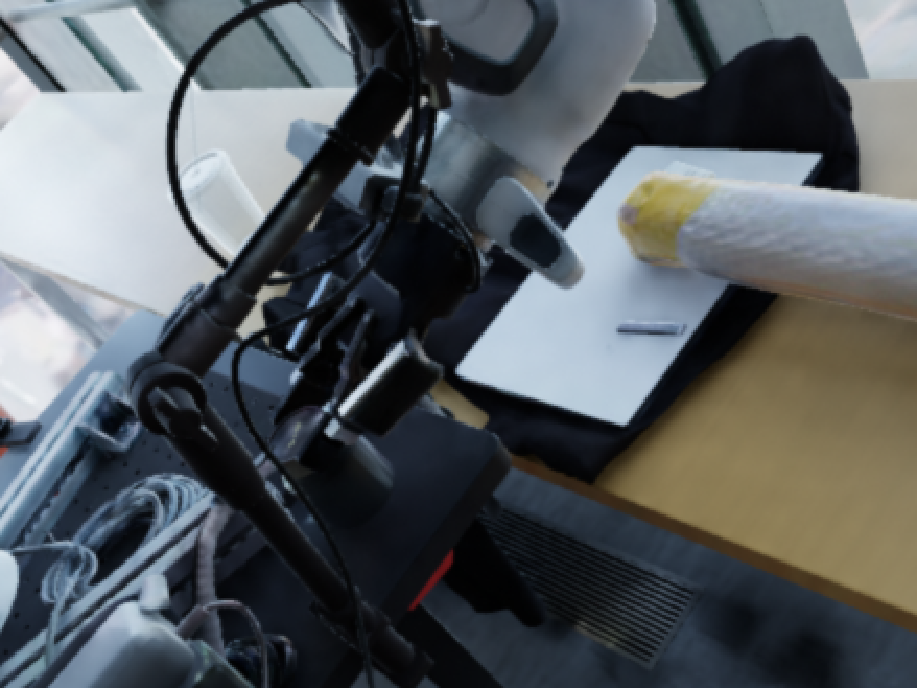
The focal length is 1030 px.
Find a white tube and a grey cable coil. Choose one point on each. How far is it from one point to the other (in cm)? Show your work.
White tube: pixel (771, 231), depth ≈ 74.4 cm
Grey cable coil: pixel (80, 553), depth ≈ 80.7 cm
Difference across the image ≈ 57.0 cm
Depth difference = 80.7 - 74.4 = 6.3 cm
Total distance = √(difference across the image² + depth difference²) = √(57.0² + 6.3²) = 57.3 cm
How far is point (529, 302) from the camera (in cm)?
94.0
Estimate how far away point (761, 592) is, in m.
1.477
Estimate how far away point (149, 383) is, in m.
0.480
